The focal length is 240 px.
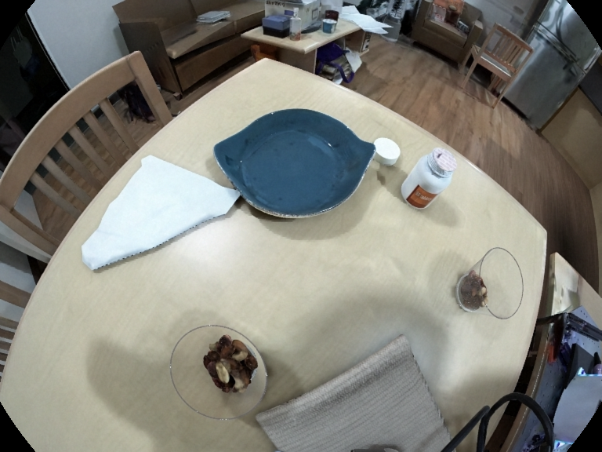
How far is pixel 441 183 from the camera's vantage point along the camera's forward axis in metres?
0.255

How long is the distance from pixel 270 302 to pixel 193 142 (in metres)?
0.277

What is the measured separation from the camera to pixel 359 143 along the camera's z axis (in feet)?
1.021

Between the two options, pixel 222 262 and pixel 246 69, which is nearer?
pixel 222 262

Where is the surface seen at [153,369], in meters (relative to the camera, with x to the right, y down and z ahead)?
(-0.178, 0.174, 0.215)

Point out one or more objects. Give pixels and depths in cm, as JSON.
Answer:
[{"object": "blue dish", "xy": [270, 158], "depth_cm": 33.0}, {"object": "white pill bottle", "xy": [433, 180], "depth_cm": 25.6}, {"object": "clear cup", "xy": [504, 281], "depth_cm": 23.5}, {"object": "white bottle cap", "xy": [390, 152], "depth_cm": 33.3}, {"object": "white napkin", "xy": [121, 234], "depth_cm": 27.3}, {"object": "wooden dining chair", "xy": [62, 121], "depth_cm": 28.5}]

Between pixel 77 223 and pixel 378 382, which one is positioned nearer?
pixel 378 382

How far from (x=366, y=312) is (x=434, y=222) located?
0.165m

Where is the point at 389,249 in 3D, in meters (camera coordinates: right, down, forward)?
(0.112, 0.029, 0.291)

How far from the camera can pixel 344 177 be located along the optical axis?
316 millimetres

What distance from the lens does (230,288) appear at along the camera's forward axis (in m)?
0.263

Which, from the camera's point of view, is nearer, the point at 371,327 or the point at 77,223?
the point at 371,327

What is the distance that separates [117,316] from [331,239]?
301 mm

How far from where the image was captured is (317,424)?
197 millimetres

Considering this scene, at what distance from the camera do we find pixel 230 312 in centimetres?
25.2

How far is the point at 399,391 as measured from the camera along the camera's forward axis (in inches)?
8.35

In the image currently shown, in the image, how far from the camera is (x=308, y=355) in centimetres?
23.8

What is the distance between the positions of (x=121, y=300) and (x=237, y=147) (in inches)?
10.41
